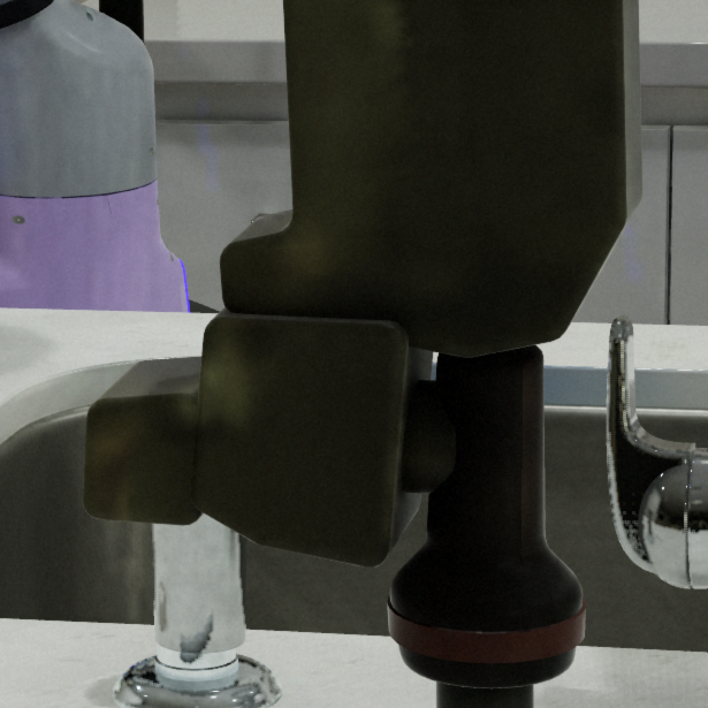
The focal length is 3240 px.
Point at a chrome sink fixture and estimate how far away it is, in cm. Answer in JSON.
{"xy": [218, 687], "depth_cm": 102.5}
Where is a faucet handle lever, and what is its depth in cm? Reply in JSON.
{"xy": [641, 510], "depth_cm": 99.2}
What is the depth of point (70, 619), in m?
1.509
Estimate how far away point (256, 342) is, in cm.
48.4
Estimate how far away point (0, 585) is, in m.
1.433
